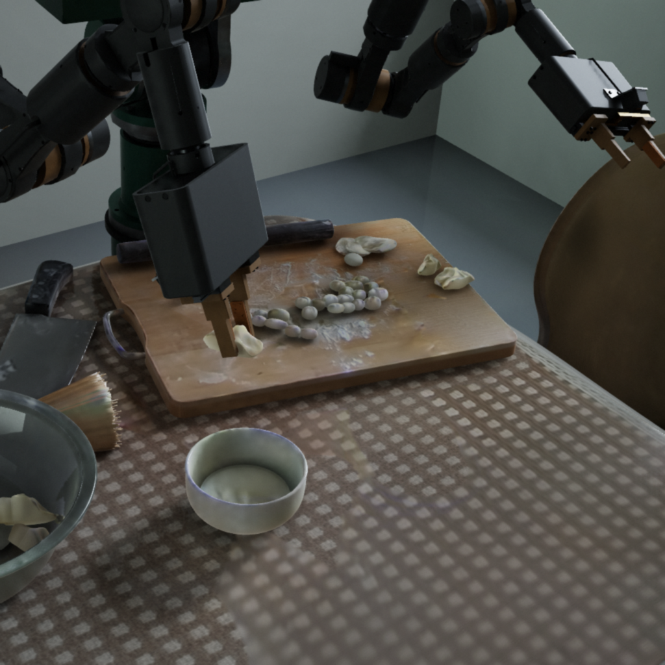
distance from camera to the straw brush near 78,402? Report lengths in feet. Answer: 3.7
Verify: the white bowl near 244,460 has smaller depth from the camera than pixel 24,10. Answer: Yes
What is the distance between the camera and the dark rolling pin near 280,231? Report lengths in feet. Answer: 4.8
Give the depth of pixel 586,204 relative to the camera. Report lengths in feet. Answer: 5.5
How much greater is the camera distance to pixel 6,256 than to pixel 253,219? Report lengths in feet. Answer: 6.0
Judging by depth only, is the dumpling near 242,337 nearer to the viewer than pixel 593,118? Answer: Yes
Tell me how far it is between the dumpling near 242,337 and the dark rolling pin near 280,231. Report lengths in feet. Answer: 1.4
